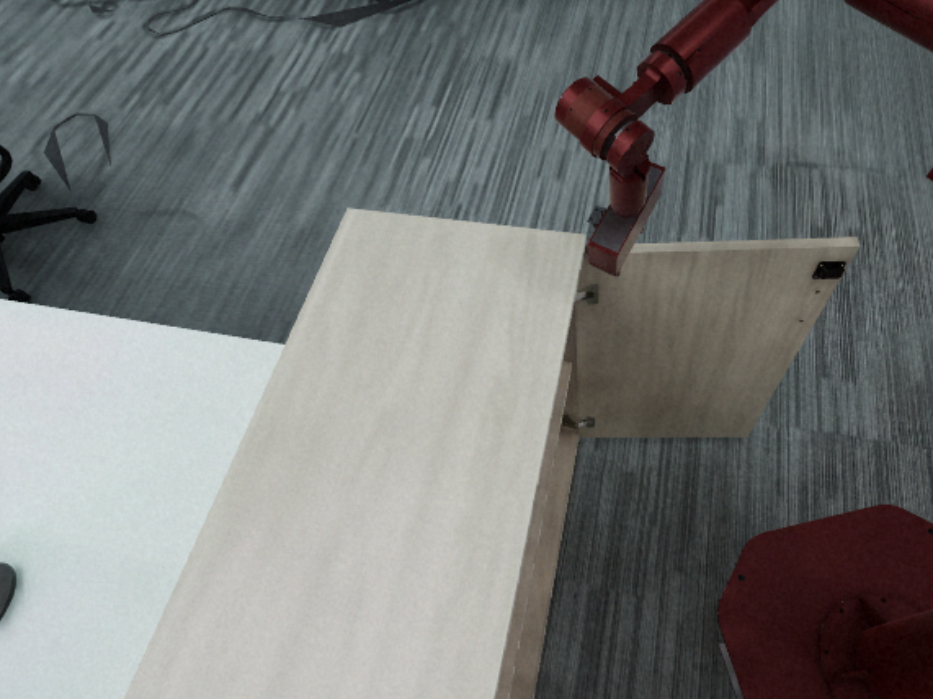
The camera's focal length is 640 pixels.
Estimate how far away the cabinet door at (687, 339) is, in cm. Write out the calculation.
Physical size ≈ 43.8 cm
Edge pixels: (577, 343), (805, 336)
Apparent size = sqrt((805 - 577)^2 + (343 - 336)^2) = 228 px
Distance from the camera = focal length * physical size / apparent size = 640 * 43.8 / 228 = 122.9 cm
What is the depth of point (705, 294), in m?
1.109
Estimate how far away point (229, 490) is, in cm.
84.0
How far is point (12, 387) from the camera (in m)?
1.138
